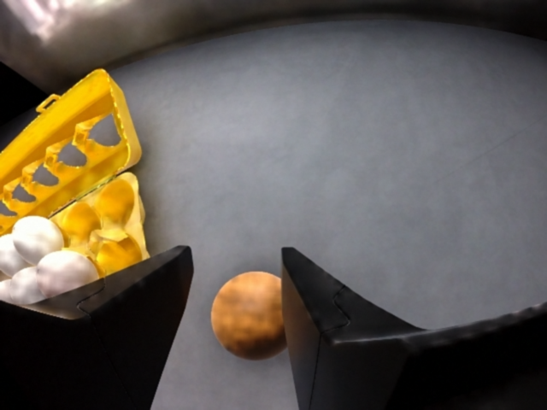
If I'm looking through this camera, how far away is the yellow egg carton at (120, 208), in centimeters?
20.6 centimeters

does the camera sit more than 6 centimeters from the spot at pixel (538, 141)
Yes

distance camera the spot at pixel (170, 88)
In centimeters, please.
25.5 centimeters

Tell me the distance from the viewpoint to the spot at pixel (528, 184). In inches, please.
5.7 inches

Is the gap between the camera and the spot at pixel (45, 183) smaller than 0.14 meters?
No

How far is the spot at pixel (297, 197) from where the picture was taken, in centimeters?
18.1 centimeters

